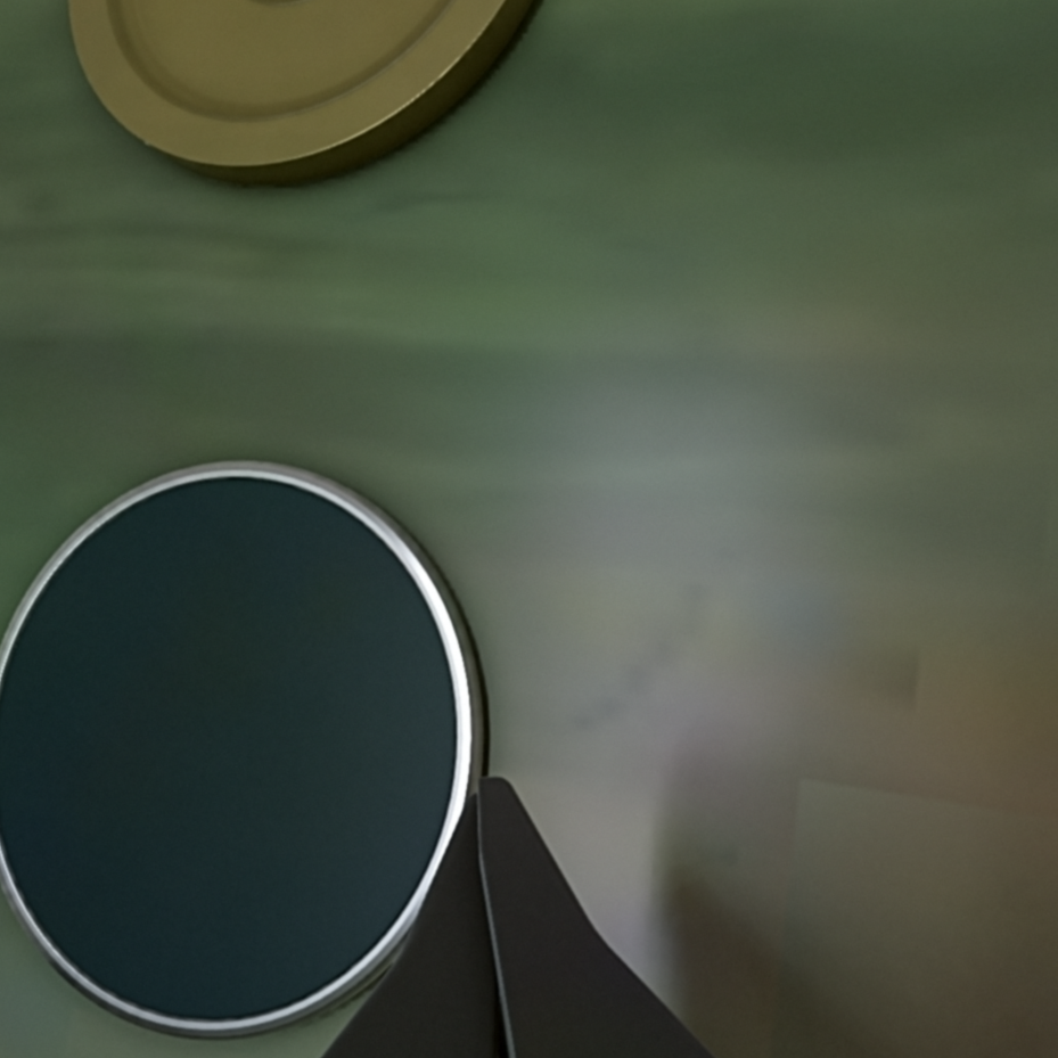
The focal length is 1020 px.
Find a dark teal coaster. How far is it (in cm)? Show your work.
Pixel: (175, 670)
Endpoints: (100, 1007), (348, 488)
Apparent size = √((348 − 100)² + (1007 − 488)²) = 575 px
Real size ≈ 10.6 cm
Distance = focal length × real size ÷ apparent size = 1020 × 10.6 ÷ 575 = 18.8 cm
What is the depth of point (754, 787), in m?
0.164
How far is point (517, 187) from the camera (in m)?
0.194
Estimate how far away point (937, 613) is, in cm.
16.0
